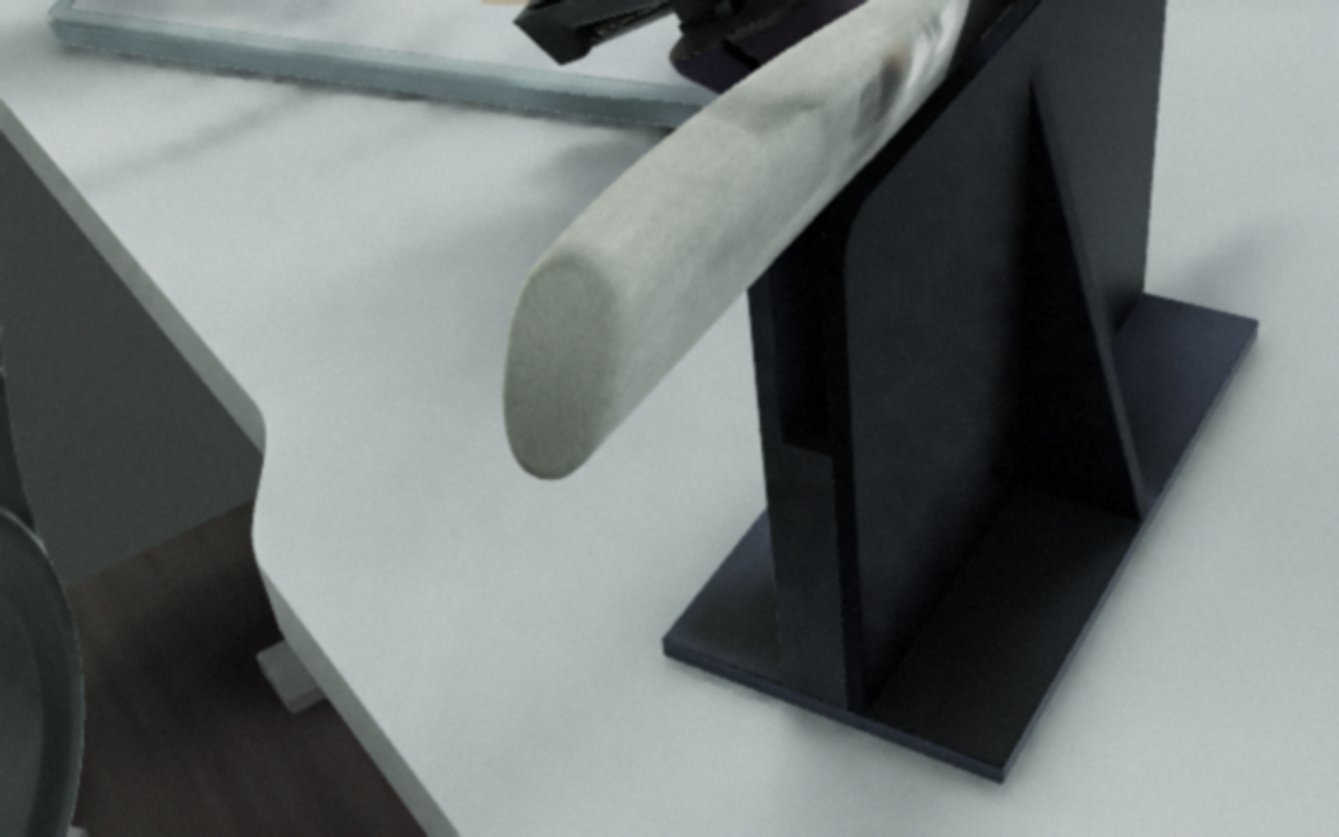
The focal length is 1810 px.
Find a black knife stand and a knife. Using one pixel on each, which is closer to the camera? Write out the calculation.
Black knife stand: pixel (955, 543), depth ≈ 38.6 cm
Knife: pixel (689, 201), depth ≈ 25.2 cm
Depths: 25.2 < 38.6
Answer: knife
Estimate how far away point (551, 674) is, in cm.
39.1
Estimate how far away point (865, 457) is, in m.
0.327
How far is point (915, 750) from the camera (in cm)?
36.3
